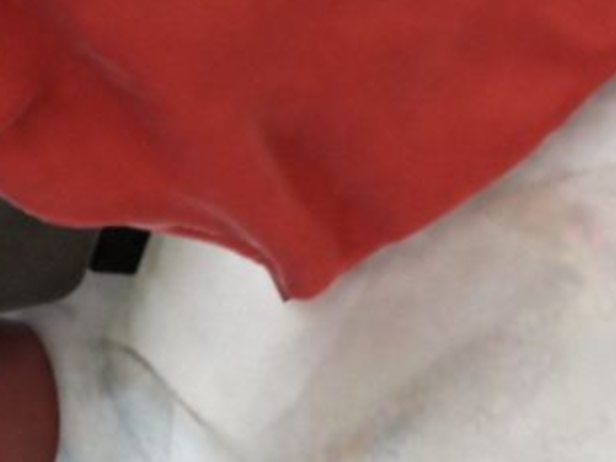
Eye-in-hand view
point (265, 261) distance from lens: 50 cm
direct distance point (305, 99)–point (499, 107): 12 cm
distance from camera to point (29, 365): 76 cm
larger camera distance point (499, 107) or point (115, 451): point (115, 451)
closest to lens, point (305, 99) or point (473, 229): point (305, 99)
